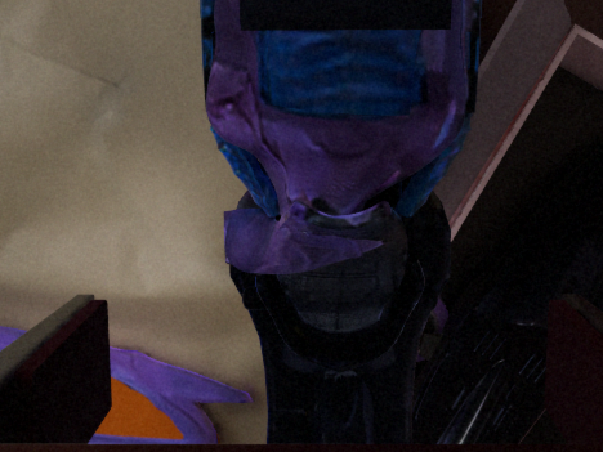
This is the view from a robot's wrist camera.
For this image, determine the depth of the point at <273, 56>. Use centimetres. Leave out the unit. 16.4
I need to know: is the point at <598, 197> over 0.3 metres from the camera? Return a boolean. True
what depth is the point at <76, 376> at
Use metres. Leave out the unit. 0.145
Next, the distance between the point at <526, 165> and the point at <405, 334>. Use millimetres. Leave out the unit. 265
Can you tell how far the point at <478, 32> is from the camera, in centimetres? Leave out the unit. 18.1
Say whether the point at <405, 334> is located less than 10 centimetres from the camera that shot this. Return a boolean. False
